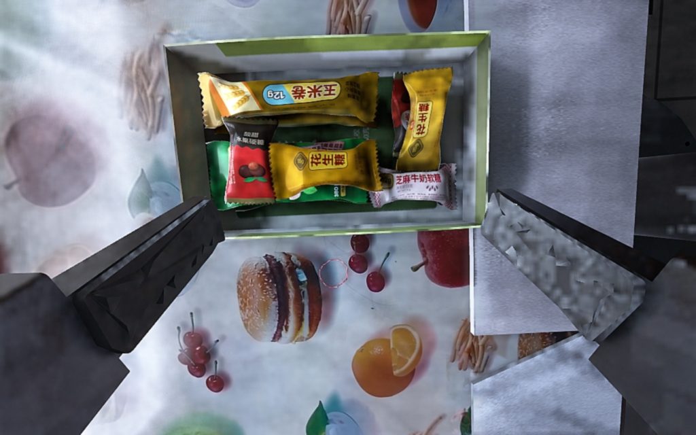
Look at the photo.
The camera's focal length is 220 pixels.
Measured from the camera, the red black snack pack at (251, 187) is 17.7 centimeters away.
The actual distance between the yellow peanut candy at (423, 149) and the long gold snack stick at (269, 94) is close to 12.9 centimeters.
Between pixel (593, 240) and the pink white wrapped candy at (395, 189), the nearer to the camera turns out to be pixel (593, 240).
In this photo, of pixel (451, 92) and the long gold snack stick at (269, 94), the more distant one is pixel (451, 92).
